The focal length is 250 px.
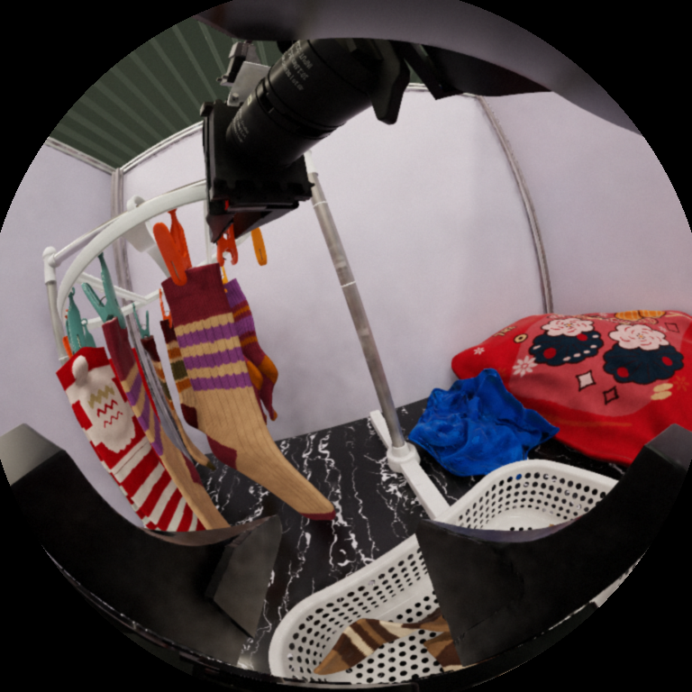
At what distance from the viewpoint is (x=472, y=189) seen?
0.555m

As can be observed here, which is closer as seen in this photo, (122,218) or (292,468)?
(122,218)

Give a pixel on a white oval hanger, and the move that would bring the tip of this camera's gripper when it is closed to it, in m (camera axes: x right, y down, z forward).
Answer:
(175, 261), offset (-0.140, -0.150, 0.063)

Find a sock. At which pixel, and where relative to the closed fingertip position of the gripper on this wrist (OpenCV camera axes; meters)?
(211, 313), offset (-0.113, -0.109, 0.086)

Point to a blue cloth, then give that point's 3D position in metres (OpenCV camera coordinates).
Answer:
(481, 438), at (0.214, 0.146, 0.338)

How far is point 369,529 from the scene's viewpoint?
11.71 inches

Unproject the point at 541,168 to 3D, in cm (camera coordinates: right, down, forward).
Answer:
(56.3, -51.1, 43.6)

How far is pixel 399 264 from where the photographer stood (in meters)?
0.580

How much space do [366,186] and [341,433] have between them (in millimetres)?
617

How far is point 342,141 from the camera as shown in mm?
499

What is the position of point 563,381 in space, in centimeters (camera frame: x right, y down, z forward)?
(36.9, 6.0, 31.0)

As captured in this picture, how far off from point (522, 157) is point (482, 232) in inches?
12.82

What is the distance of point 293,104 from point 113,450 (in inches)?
11.56

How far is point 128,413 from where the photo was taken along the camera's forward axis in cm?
18.0

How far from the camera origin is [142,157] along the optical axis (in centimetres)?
41.8

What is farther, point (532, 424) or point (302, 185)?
point (532, 424)

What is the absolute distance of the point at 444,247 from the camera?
582mm

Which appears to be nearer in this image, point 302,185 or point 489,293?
point 302,185

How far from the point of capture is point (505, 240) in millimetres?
593

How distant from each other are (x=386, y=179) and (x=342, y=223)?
0.171 meters
